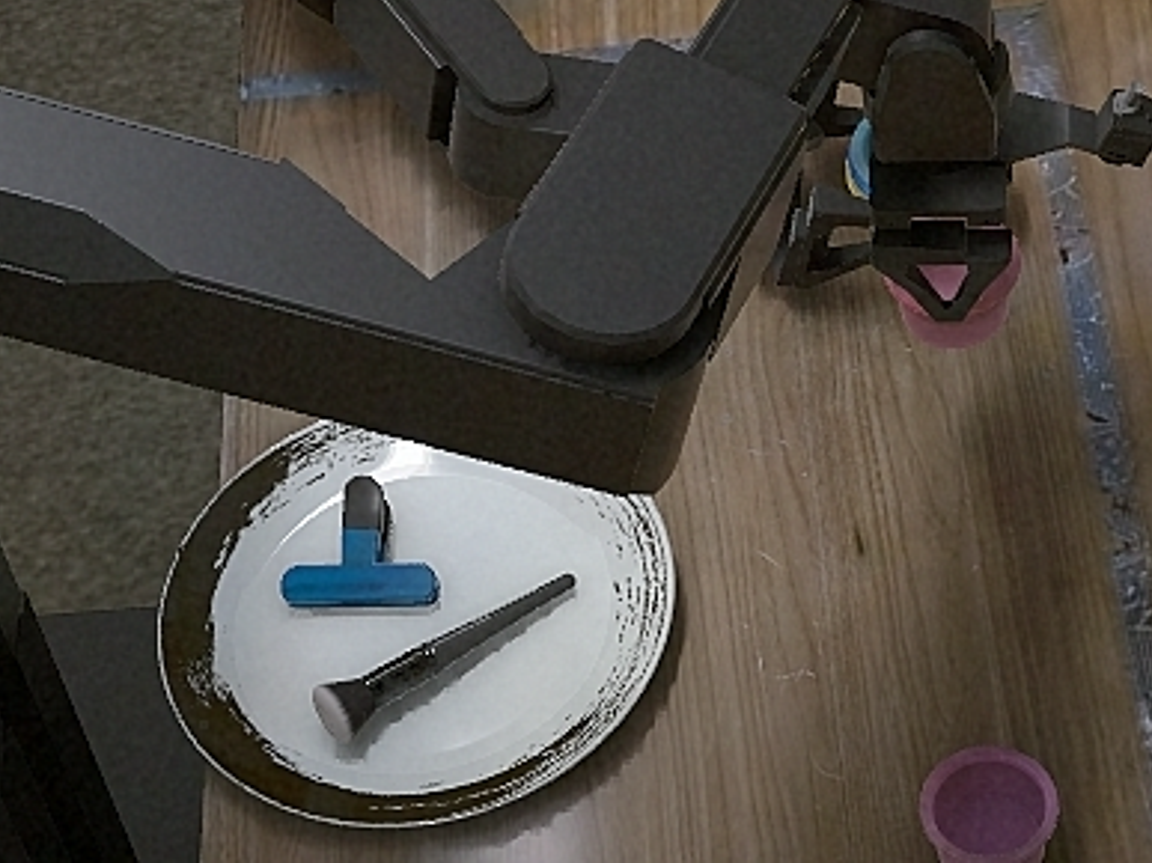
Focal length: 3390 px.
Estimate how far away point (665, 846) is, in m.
1.633
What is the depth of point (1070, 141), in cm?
162.1
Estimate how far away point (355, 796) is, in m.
1.653
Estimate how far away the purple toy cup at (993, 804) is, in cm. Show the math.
True size: about 6.5 cm
Opposite edges: (919, 804), (1059, 804)
Apparent size = 1059 - 919 = 140 px
Depth = focal length * true size / apparent size = 3390 * 6.5 / 140 = 157.4 cm
